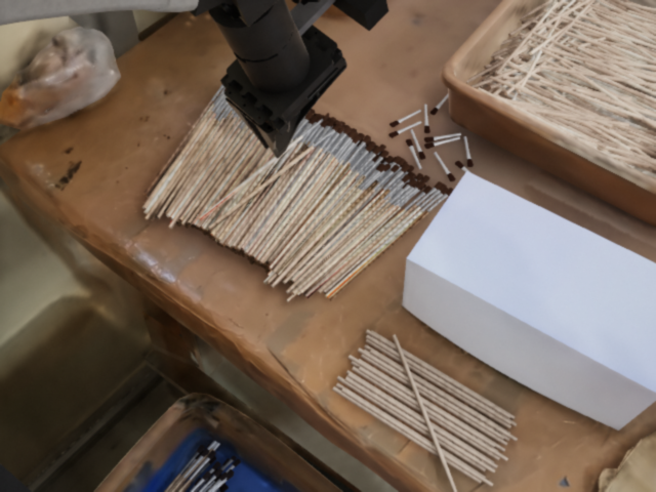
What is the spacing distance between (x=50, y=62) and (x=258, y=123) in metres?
0.261

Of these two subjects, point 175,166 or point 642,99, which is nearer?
point 175,166

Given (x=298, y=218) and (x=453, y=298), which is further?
(x=298, y=218)

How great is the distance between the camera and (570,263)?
649mm

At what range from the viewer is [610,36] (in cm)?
89.1

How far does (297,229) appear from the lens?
75.0cm

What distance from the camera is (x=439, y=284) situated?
64.7 cm

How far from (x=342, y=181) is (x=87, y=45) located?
1.031ft

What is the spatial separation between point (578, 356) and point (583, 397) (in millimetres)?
61

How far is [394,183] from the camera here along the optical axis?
798 millimetres

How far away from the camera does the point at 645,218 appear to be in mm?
786

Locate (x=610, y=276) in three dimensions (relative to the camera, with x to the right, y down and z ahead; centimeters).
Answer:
(23.6, 2.5, 64.5)

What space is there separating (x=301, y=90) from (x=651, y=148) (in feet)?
1.275

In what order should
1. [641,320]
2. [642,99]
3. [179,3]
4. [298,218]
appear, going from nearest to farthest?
[179,3] → [641,320] → [298,218] → [642,99]

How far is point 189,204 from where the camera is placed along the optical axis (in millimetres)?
763

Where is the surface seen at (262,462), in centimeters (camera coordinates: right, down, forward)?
(-7.3, 24.4, 86.9)

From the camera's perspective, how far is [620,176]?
0.756 metres

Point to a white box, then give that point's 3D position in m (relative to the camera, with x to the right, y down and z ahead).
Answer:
[581,325], at (0.204, 0.064, 0.620)

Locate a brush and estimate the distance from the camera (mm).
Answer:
(235, 207), 752 mm
